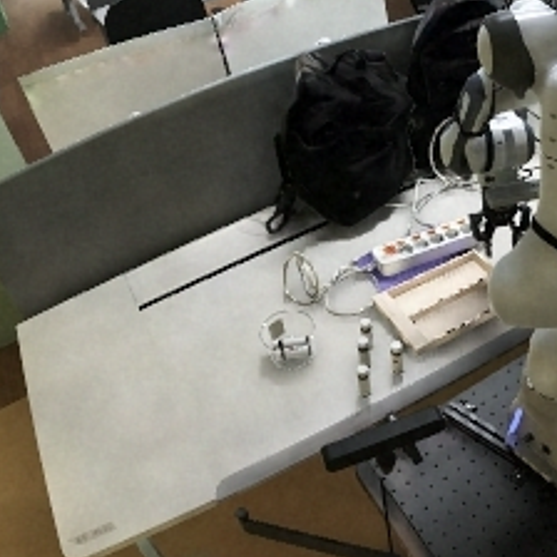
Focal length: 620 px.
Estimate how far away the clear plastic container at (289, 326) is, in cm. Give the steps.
True size ~ 13.1 cm
Edge pixels: (287, 310), (287, 368)
Size in the image = 368 - 310 = 58 px
Depth = focal length * true size / size in the image = 620 * 13.1 / 58 = 140.0 cm
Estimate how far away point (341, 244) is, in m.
1.56
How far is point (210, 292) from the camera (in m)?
1.56
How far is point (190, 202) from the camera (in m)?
1.65
